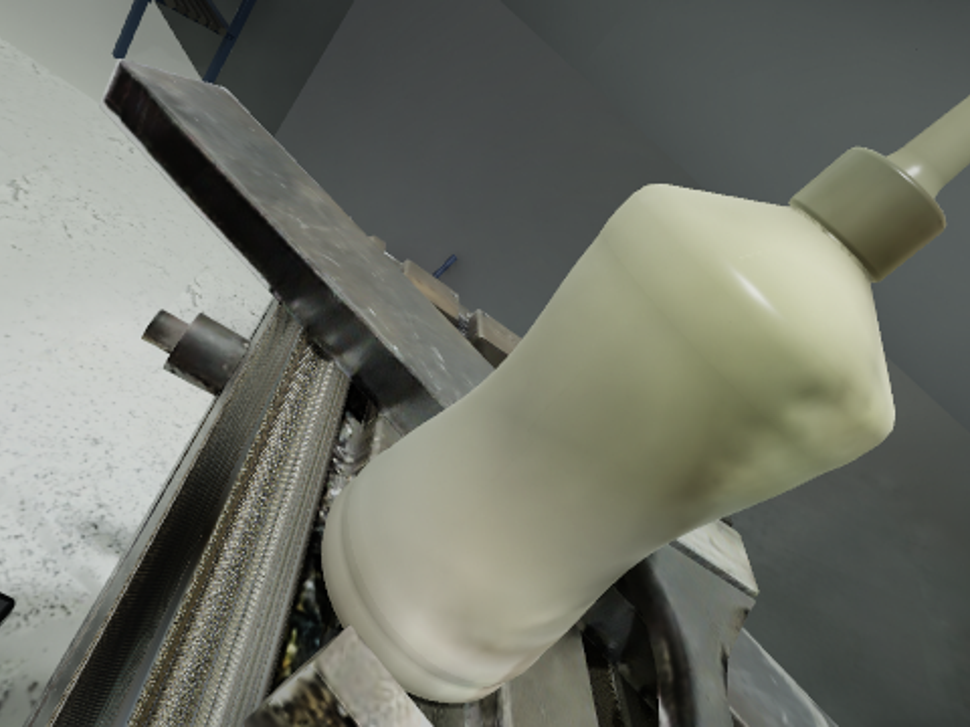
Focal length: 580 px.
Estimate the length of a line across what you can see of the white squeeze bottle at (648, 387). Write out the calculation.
Real span ≈ 15.5 cm
Edge pixels: (327, 594), (853, 256)
Apparent span = √((853 - 327)² + (594 - 256)²) = 625 px
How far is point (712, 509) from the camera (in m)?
0.133
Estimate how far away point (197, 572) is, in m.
0.153
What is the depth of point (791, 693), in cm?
26.3
